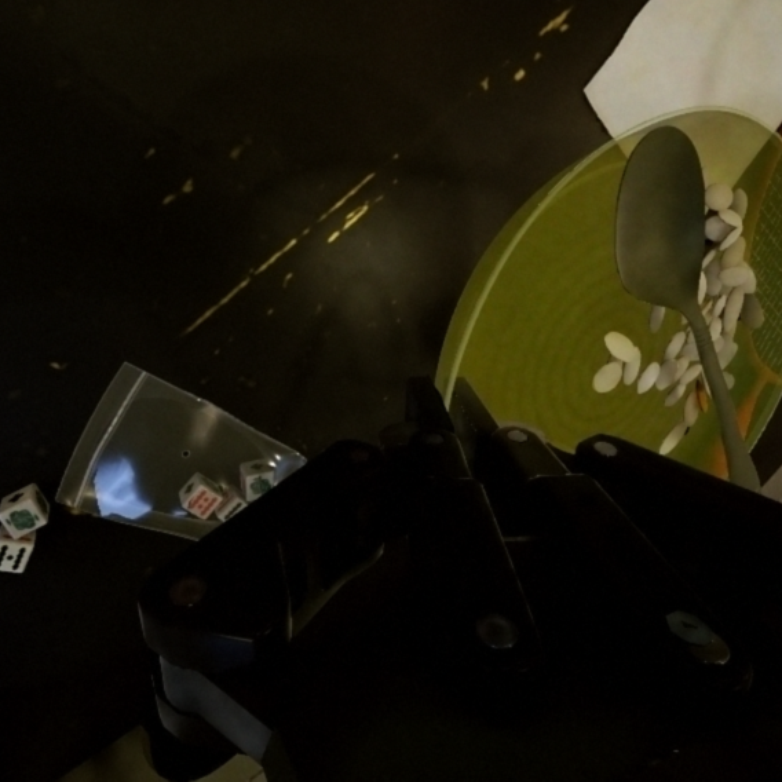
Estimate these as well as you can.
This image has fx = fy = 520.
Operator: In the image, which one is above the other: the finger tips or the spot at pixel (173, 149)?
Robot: the spot at pixel (173, 149)
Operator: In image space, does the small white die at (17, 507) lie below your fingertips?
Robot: yes
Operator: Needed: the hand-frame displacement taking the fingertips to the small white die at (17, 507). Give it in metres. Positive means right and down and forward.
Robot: (-0.178, 0.076, 0.055)
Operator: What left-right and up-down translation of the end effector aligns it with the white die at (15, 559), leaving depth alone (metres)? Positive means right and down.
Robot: (-0.183, 0.104)
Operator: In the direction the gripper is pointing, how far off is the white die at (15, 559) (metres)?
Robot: 0.052
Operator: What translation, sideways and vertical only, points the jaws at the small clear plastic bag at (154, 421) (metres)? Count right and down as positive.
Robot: (-0.121, 0.049)
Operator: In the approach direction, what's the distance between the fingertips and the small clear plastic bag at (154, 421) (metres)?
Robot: 0.084
